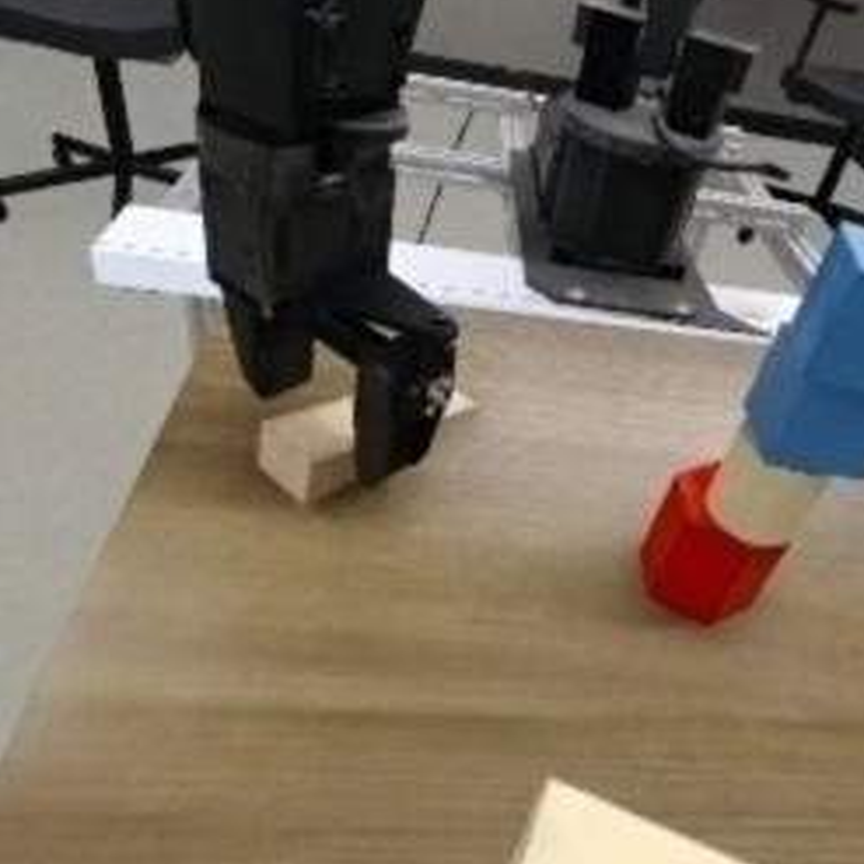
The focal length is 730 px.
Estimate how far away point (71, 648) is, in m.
0.206
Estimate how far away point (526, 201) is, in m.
0.522
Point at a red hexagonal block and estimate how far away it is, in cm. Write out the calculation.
Position in the image: (711, 585)
Edges: (657, 514), (765, 582)
Apparent size = sqrt((765 - 657)**2 + (582 - 514)**2) = 128 px
True size ~ 4.2 cm
Distance from the camera = focal length * true size / apparent size = 730 * 4.2 / 128 = 24.0 cm
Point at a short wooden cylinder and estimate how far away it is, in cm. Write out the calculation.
Position in the image: (778, 505)
Edges: (721, 464), (803, 519)
Apparent size = sqrt((803 - 721)**2 + (519 - 464)**2) = 99 px
True size ~ 2.9 cm
Distance from the camera = focal length * true size / apparent size = 730 * 2.9 / 99 = 21.4 cm
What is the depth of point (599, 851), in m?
0.069
